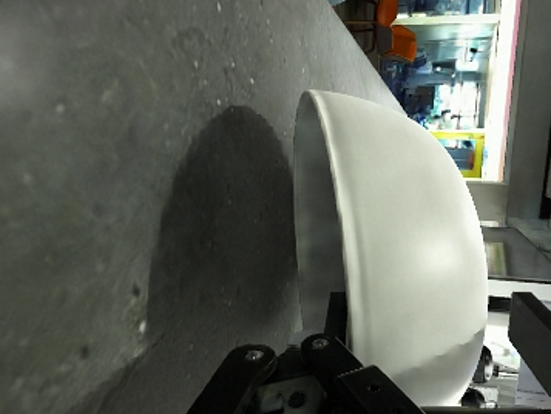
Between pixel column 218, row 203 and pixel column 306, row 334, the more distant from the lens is pixel column 218, row 203.
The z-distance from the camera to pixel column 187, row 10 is 15.5cm.
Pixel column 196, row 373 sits 16.7cm from the camera.
